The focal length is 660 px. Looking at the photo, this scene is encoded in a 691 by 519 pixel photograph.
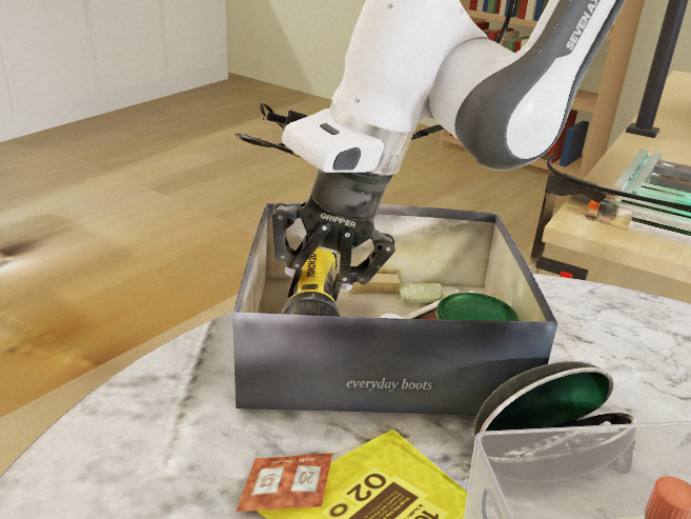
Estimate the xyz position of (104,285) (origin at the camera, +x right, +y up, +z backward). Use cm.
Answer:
(-80.9, -8.9, -222.2)

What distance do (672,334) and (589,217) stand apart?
0.780 feet

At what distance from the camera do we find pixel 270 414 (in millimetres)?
660

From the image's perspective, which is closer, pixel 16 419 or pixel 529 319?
pixel 529 319

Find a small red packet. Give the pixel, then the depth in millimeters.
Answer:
(273,476), 576 millimeters

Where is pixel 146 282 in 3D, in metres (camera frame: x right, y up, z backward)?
(-0.678, -0.079, -2.254)

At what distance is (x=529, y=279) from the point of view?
711 millimetres

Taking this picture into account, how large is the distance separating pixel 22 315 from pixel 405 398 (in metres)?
1.75

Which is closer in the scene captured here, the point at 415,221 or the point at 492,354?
the point at 492,354

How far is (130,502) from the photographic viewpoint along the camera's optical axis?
0.56 meters

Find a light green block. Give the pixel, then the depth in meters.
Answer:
[420,297], 0.855 meters

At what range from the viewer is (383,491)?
573 millimetres

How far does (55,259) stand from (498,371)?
2.09 meters

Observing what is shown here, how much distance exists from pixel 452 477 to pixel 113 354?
1.51m

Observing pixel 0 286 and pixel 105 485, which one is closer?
pixel 105 485

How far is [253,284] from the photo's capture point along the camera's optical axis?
2.446 feet

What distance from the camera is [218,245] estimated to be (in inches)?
99.08

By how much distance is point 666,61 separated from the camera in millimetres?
1278

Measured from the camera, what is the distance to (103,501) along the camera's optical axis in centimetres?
55.4
